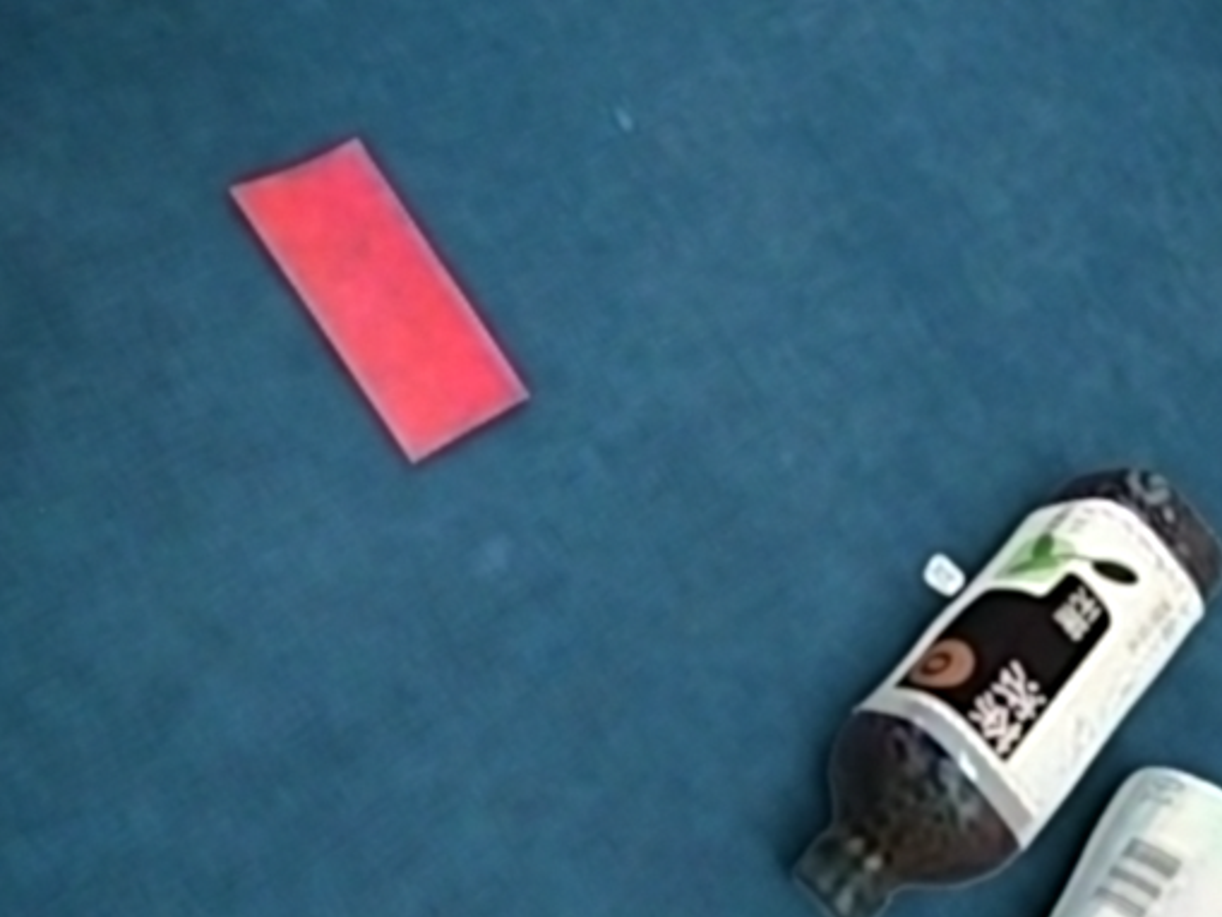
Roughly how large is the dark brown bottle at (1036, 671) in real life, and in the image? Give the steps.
Physical span ≈ 17.1 cm
Edge pixels: (864, 859), (1190, 504)
Apparent span = sqrt((1190 - 864)^2 + (859 - 504)^2) = 482 px
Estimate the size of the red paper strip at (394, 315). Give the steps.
Physical span ≈ 10.9 cm
Edge pixels: (296, 168), (470, 429)
Apparent span = sqrt((470 - 296)^2 + (429 - 168)^2) = 314 px
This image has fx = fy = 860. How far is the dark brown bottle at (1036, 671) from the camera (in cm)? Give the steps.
Distance from the camera = focal length * physical span / apparent span = 860 * 17.1 / 482 = 30.5 cm
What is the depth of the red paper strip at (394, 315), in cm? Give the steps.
Distance from the camera = focal length * physical span / apparent span = 860 * 10.9 / 314 = 29.9 cm
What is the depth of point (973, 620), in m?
0.298
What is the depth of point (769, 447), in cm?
33.3
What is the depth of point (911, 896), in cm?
31.3
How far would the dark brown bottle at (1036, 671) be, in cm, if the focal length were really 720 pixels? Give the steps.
Distance from the camera = focal length * physical span / apparent span = 720 * 17.1 / 482 = 25.5 cm
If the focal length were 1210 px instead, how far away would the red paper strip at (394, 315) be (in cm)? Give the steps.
Distance from the camera = focal length * physical span / apparent span = 1210 * 10.9 / 314 = 42.0 cm
